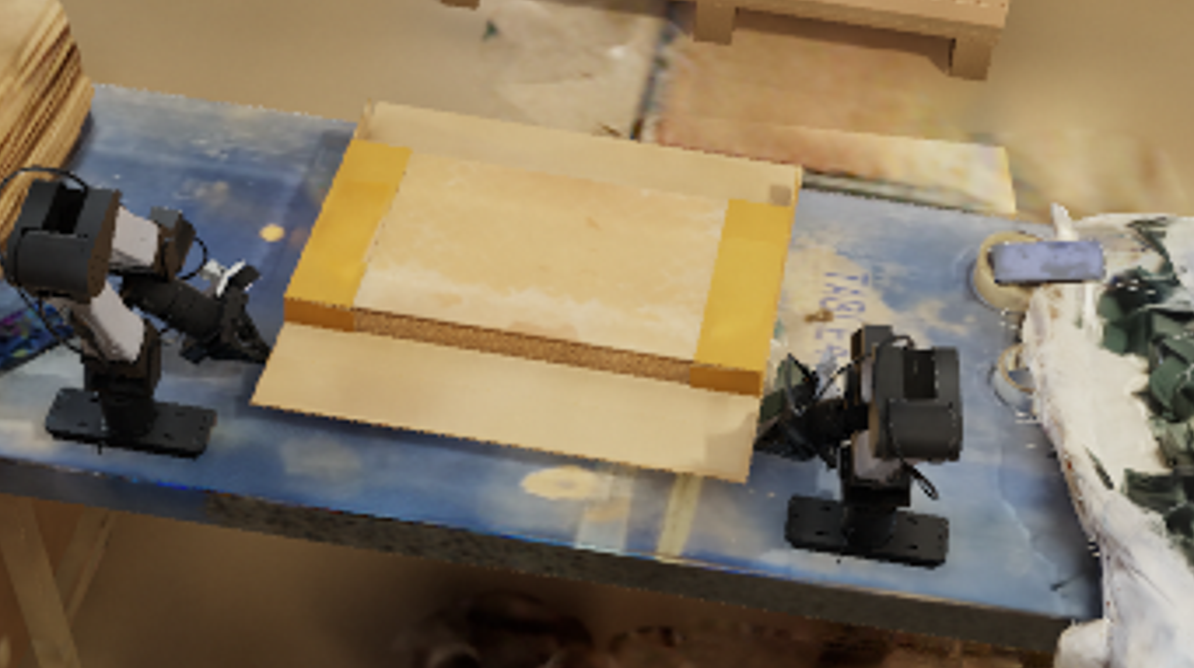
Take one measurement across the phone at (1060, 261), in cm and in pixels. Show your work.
Real span ≈ 15.5 cm
Endpoints: (991, 264), (1105, 260)
Apparent span = √((1105 − 991)² + (264 − 260)²) = 114 px
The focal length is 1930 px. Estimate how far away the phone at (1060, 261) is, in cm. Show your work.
Depth = focal length × real span / apparent span = 1930 × 15.5 / 114 = 262.4 cm
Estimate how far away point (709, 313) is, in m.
2.511
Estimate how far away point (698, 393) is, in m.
2.482
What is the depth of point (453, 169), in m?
2.660
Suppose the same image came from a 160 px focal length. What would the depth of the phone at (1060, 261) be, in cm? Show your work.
Depth = focal length × real span / apparent span = 160 × 15.5 / 114 = 21.8 cm
